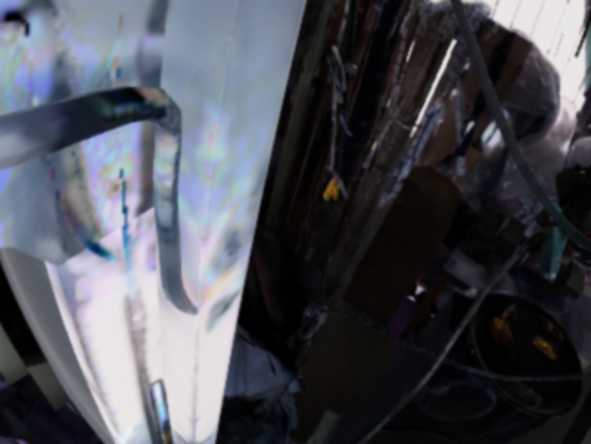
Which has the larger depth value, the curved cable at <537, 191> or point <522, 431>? point <522, 431>
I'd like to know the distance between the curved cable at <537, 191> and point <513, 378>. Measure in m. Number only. 0.250
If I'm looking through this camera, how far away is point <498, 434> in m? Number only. 0.661
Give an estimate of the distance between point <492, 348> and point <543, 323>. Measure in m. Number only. 0.170
